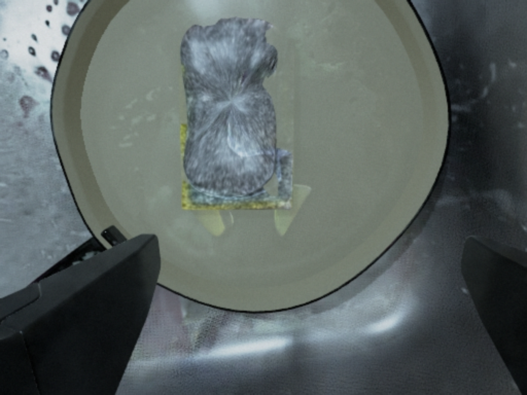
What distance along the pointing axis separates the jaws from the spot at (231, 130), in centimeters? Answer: 15.4 centimeters
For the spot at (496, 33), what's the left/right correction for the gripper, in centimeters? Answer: 9.3 centimeters right
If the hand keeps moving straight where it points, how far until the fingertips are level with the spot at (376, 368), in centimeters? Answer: 12.0 centimeters
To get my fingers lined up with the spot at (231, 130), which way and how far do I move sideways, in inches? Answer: 1.5 inches left
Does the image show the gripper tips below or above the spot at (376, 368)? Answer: above
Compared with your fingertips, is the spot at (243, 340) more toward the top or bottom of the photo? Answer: bottom
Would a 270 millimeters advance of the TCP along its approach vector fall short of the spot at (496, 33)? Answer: no
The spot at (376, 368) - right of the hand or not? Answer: yes
